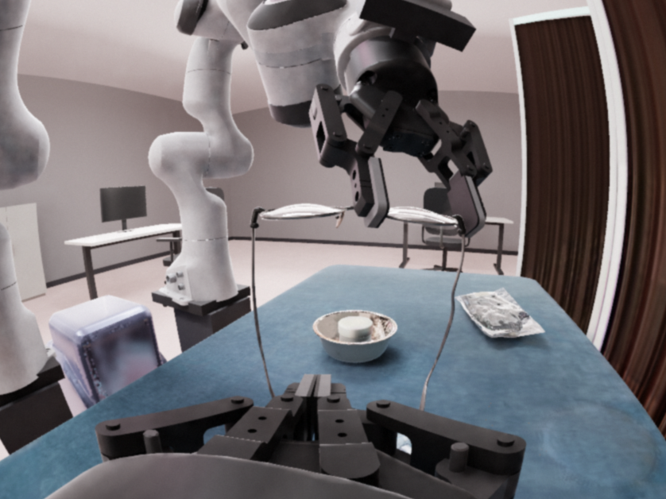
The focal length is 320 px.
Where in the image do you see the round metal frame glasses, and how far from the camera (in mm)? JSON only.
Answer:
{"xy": [311, 213], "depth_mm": 173}

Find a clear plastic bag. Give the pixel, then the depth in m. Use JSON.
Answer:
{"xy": [495, 311], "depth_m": 0.556}

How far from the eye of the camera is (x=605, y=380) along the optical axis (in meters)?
0.318

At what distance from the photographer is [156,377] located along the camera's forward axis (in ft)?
1.274

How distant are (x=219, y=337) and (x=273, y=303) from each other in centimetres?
20.3

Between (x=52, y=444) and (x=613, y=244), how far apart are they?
0.887 m

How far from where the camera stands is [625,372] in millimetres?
356

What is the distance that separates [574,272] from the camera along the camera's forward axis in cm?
87.2

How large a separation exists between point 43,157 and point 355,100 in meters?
0.451

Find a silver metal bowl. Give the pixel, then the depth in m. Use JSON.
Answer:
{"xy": [331, 342], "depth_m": 0.439}

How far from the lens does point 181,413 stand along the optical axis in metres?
0.087

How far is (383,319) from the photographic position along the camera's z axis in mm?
515

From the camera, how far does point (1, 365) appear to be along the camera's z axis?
24.5cm

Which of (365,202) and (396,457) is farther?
(365,202)

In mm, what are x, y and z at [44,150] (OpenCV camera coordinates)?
(-419, -148, 309)

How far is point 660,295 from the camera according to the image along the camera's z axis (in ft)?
0.991

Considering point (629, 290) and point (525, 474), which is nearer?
point (525, 474)

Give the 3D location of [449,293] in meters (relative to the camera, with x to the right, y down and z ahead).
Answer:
(0.299, 0.112, 0.772)

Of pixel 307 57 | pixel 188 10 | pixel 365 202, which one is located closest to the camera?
pixel 365 202

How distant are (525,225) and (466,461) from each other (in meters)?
1.161
